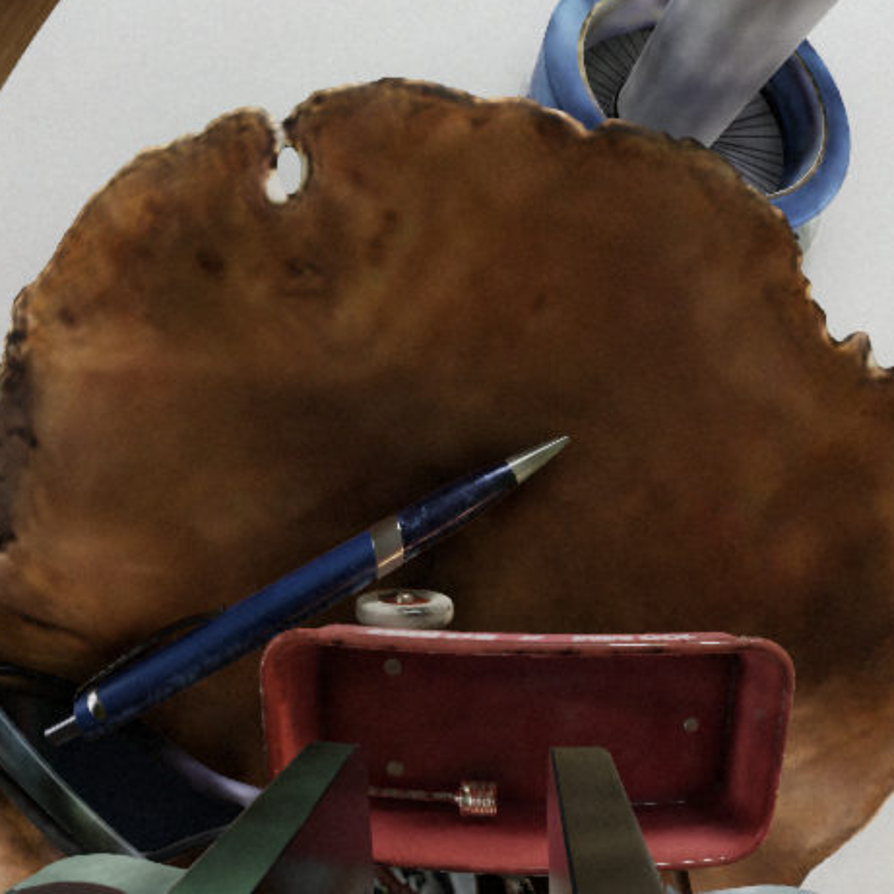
| gripper tip distance to the blue pen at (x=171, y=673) | 84 millimetres |
| gripper tip distance to the point at (x=722, y=346) | 111 millimetres |
| gripper tip distance to the point at (x=192, y=284) | 109 millimetres |
| gripper tip distance to the point at (x=637, y=415) | 103 millimetres |
